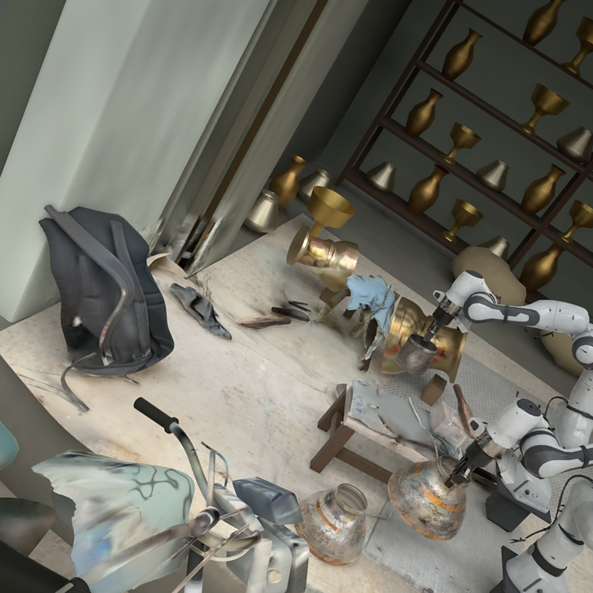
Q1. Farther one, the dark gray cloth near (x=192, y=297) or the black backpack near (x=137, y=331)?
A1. dark gray cloth

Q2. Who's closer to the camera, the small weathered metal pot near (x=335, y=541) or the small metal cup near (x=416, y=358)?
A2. small weathered metal pot

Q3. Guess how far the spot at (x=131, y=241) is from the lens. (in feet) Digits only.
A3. 7.3

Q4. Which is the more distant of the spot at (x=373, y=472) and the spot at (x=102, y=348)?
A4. spot at (x=373, y=472)

